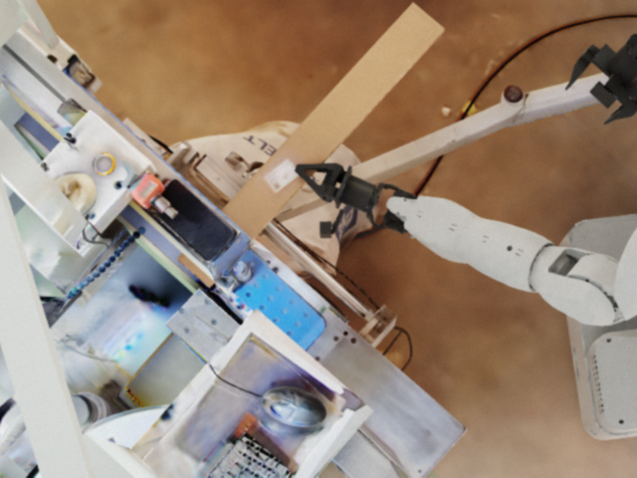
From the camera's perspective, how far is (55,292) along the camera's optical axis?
293.4 cm

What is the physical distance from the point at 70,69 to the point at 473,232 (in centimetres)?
82.4

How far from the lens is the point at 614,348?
11.666ft

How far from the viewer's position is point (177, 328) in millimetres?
3030

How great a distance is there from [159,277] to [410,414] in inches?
25.28

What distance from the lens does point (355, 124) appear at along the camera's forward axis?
3093 millimetres

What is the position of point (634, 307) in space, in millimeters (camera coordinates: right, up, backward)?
(531, -115, -2719)

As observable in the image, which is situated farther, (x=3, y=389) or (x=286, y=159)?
(x=3, y=389)

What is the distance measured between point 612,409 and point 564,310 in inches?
31.24

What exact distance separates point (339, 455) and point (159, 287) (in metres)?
0.586

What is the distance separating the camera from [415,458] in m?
2.998

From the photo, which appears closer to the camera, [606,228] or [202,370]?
[202,370]

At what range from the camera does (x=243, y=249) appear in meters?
2.948

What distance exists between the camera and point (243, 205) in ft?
10.056

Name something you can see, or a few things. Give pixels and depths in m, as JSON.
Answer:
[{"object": "long tan panel", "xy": [420, 34], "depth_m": 3.127}, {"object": "black computer mouse", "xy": [299, 412], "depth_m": 2.680}]

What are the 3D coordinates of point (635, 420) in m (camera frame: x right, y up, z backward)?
(0.689, -0.395, -3.515)

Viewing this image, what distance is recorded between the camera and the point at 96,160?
2.755 metres

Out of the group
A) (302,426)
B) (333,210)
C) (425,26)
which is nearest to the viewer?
(302,426)
